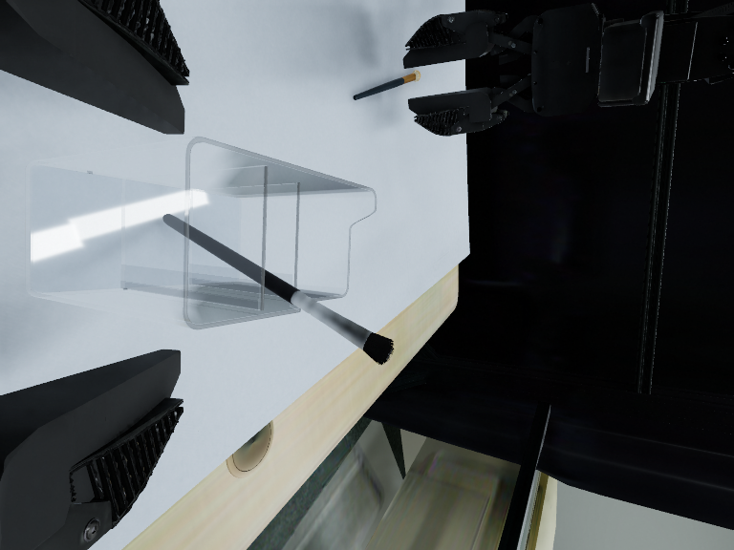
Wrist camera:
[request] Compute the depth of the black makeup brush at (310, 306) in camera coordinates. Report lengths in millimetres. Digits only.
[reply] 187
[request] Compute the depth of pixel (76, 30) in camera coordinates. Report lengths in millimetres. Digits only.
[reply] 103
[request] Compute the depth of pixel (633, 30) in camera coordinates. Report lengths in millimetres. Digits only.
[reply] 254
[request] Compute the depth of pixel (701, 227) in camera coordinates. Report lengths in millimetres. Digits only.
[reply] 1405
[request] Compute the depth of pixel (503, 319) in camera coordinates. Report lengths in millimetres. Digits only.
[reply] 1892
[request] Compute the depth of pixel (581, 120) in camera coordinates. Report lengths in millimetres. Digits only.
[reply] 1528
